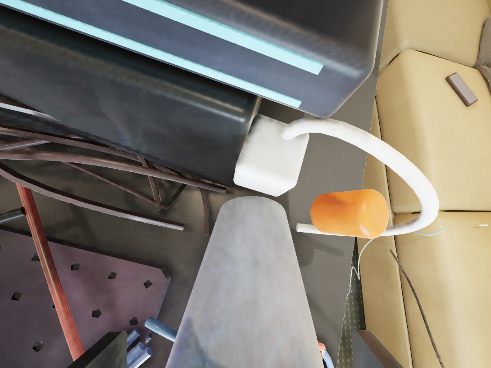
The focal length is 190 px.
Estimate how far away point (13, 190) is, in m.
0.144
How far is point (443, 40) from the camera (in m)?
0.697
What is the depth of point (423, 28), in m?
0.675
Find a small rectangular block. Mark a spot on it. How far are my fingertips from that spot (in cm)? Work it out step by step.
Where the fingertips would meet: at (243, 332), depth ≈ 8.4 cm
Small rectangular block: at (453, 82), depth ≈ 62.8 cm
Ahead = object depth - fingertip depth = 62.8 - 8.4 = 54.4 cm
Right of the fingertips ≈ 66.8 cm
Down from the fingertips ≈ -45.1 cm
Straight-line distance = √(ahead² + right² + down²) = √(54.4² + 66.8² + (-45.1)²) = 97.2 cm
